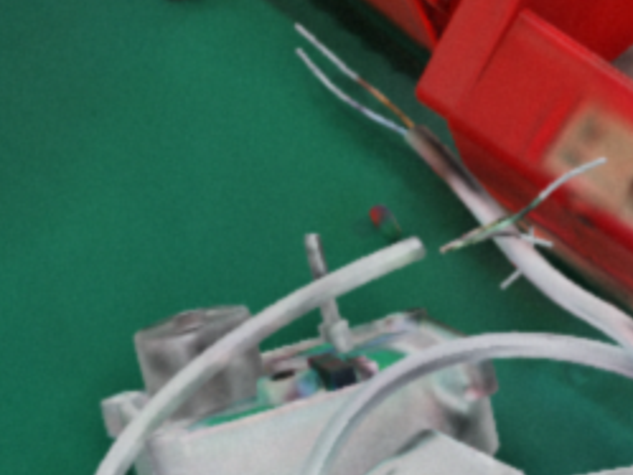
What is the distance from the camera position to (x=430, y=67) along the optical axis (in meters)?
0.771

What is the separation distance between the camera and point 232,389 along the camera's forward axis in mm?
739

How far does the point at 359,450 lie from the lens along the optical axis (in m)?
0.718

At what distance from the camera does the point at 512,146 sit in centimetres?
76.1

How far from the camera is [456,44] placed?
30.25 inches

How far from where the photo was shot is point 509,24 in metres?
0.763

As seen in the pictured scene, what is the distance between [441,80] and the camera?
0.770 meters

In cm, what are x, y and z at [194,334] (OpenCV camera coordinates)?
(-2.3, 1.9, 73.6)

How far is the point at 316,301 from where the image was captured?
73.9cm

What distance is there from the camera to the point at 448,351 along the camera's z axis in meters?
0.694

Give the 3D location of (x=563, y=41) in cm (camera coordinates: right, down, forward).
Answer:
(4.9, -3.9, 75.9)

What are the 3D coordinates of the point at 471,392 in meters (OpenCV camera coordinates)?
(0.029, 0.029, 0.722)
